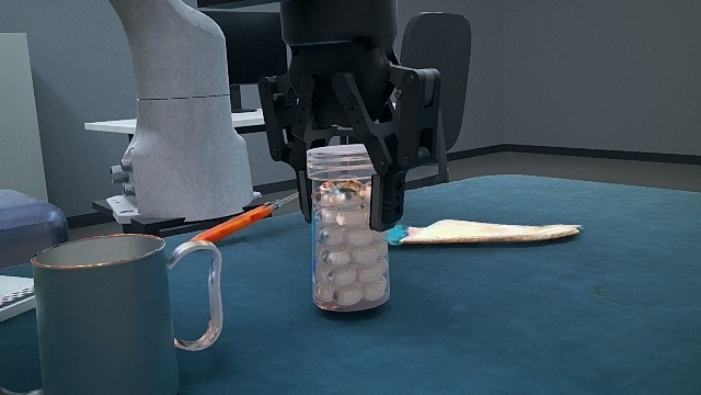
Question: how far away is the metal cup at <108, 278> from the camera in this shot
Measure in millimetres. Tell me briefly.
Answer: Approximately 316 mm.

Question: how far away is the ladle at <207, 235> from the camera in this shot
Measure in millimetres. Tell me briefly.
Answer: Approximately 659 mm.

Question: how far away is the spot at <34, 327> from the camera in this shot
Measure in millimetres. Tell me briefly.
Answer: Approximately 468 mm.

Question: how far away is the spot at <174, 10> from the camera in this shot
Measure in millimetres. Tell me briefly.
Answer: Approximately 751 mm.

Question: how far away is the spot at <279, 130> from the camera in this shot
Measure in millimetres. Tell me briefly.
Answer: Approximately 475 mm.

Question: how far away is the spot at <283, 23> from the camera in this shot
Measure in millimetres. Tell me briefly.
Answer: Approximately 426 mm.

Question: Camera-to-spot at <152, 218> range in millimetres? Answer in a sentence.
Answer: Its depth is about 780 mm.

Question: Say the depth of the spot at <191, 361>. Measure in millimetres. Tell me briefly.
Answer: Close to 399 mm.

